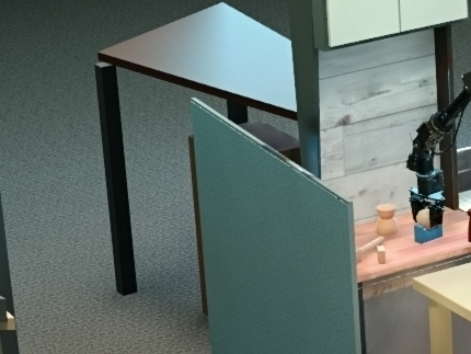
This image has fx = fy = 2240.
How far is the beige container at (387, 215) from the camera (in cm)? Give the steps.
Real span ~ 6.4 cm
Endpoints: (387, 204), (387, 235)
Span in pixels = 235 - 204 = 31 px
Depth = focal length * real span / span in pixels = 2240 * 6.4 / 31 = 462.5 cm
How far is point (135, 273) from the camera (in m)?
5.74
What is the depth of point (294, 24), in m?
4.37
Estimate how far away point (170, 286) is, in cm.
578.1
